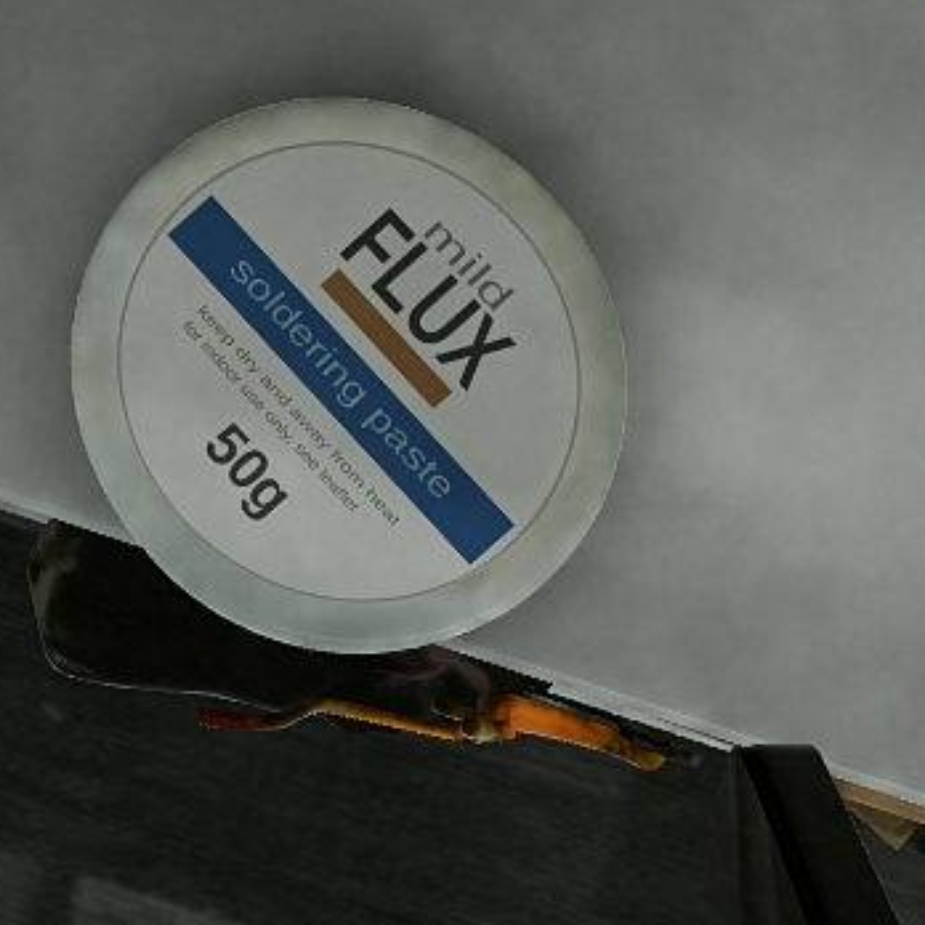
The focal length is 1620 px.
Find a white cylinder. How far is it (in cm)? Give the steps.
Pixel: (285, 352)
Edges: (71, 376), (627, 376)
Apparent span = 627 − 71 = 556 px
Real span ≈ 6.1 cm
Distance from the camera = focal length × real span / apparent span = 1620 × 6.1 / 556 = 17.8 cm
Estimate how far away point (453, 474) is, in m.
0.178
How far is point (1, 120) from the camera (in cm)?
21.1
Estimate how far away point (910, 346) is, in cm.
20.8
